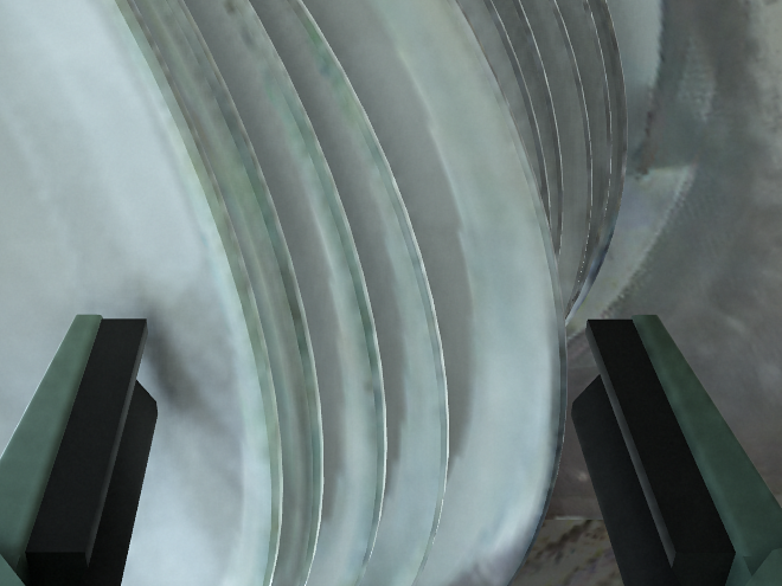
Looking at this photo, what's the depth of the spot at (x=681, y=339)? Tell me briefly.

Close to 32.4 centimetres.

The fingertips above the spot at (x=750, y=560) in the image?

Yes.

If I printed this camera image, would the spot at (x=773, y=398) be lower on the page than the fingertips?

Yes.

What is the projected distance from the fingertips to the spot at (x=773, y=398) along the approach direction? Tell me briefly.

9.4 centimetres.

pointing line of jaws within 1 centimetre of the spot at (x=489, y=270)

No.

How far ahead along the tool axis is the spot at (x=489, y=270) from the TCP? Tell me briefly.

1.0 centimetres or so.

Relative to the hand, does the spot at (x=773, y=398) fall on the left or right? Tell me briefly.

Should be right.

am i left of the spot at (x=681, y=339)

Yes.

